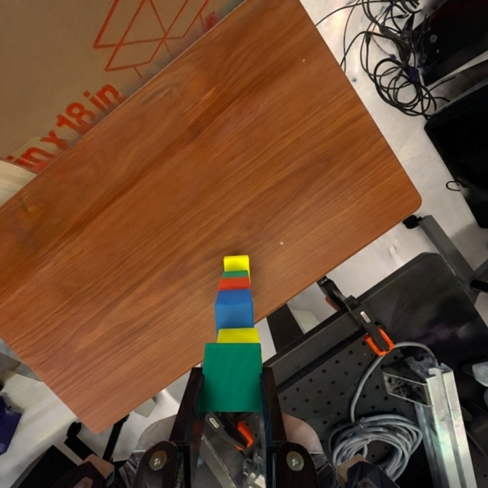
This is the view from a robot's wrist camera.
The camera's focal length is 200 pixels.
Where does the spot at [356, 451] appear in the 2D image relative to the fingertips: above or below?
below

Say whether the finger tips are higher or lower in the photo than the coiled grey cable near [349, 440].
higher

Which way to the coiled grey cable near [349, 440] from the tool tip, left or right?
right

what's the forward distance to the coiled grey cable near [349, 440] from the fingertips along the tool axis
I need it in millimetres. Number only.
170

